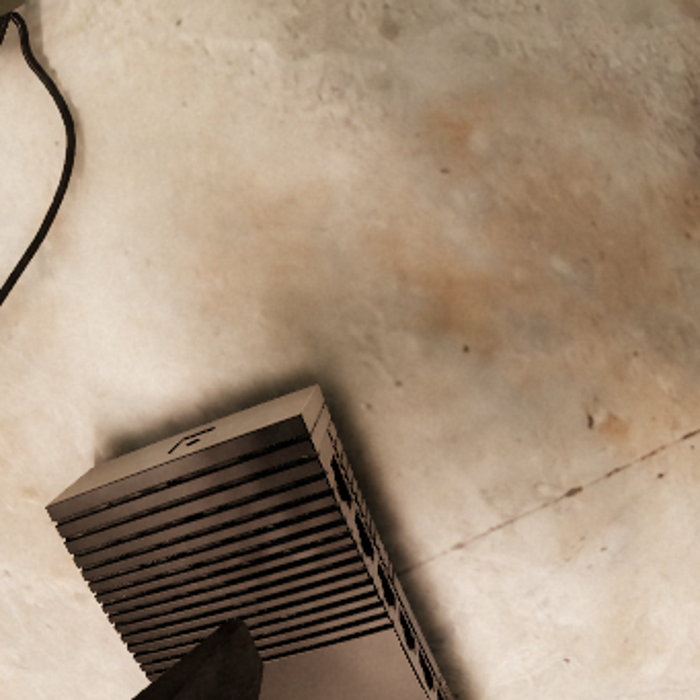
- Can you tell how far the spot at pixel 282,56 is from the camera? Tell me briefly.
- 12.8 cm.
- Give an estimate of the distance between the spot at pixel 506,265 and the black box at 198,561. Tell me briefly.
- Straight line: 9.5 cm.
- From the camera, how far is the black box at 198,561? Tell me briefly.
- Roughly 12.2 cm from the viewpoint.
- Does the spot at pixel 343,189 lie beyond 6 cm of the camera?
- Yes.
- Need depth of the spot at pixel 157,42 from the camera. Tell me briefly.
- It's roughly 13.0 cm from the lens.
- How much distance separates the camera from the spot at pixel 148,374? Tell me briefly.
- Maybe 14.4 cm.
